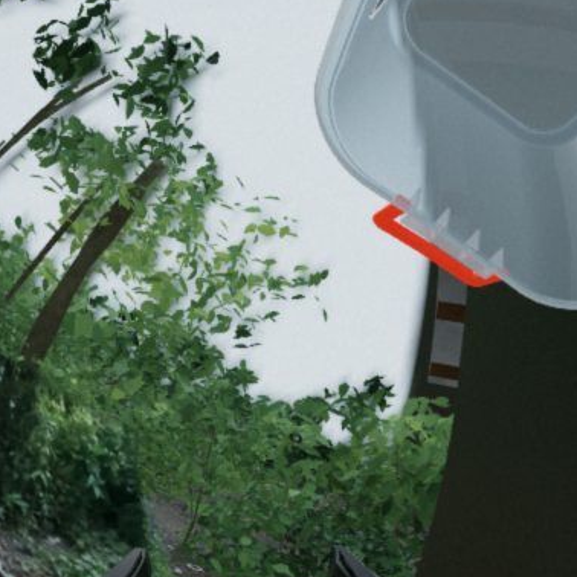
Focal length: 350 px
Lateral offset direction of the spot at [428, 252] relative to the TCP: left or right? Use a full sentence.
To center on the spot at [428, 252], the arm must translate right.
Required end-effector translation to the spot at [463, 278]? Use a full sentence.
Measured from the fingertips in the gripper frame, the spot at [463, 278] lies 0.153 meters right, 0.099 meters up and 0.122 meters forward.
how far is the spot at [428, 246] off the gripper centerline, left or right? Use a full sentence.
The sideways correction needed to align the end effector with the spot at [428, 246] is 0.122 meters right.
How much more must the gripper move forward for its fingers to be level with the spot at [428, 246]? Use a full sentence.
Along the tool axis, the spot at [428, 246] sits beyond the tool tip by 0.121 meters.
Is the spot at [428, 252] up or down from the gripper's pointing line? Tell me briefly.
Move up.
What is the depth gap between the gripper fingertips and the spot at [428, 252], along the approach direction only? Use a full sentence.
The forward offset of the spot at [428, 252] from the gripper's fingertips along the approach axis is 0.122 meters.
